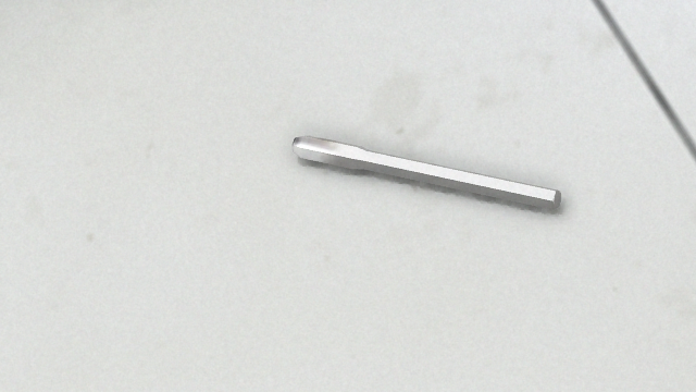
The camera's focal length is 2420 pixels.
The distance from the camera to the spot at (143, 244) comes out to 41.0 inches.
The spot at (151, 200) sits 41.4 inches from the camera.
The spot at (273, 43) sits 42.1 inches from the camera.
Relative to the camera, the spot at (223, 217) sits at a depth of 40.8 inches.
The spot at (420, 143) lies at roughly 40.4 inches from the camera.
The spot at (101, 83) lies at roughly 42.8 inches from the camera.
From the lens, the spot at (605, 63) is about 40.1 inches away.
